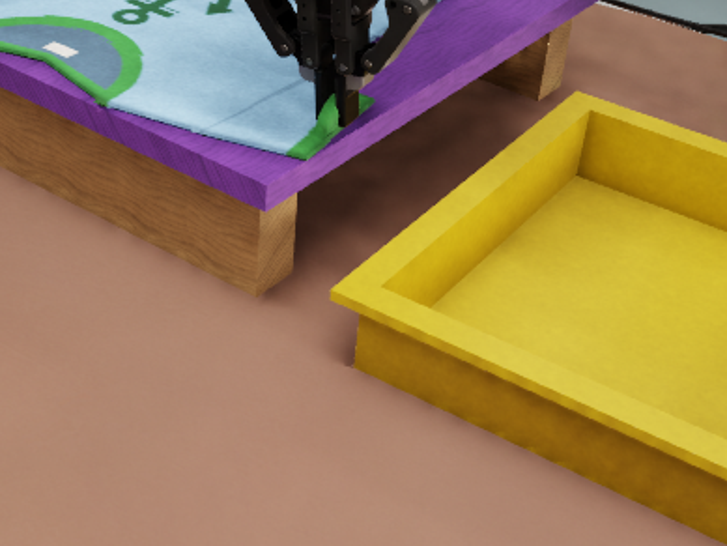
Measured from the camera, the farther of point (x=438, y=492) and point (x=335, y=281) is point (x=335, y=281).
From where the picture was taken, point (x=653, y=537) is about 76.1 centimeters away.
The direct distance between the tub at (x=638, y=253) and the low rectangular platform at (x=120, y=161) works out to 37.9 centimeters.
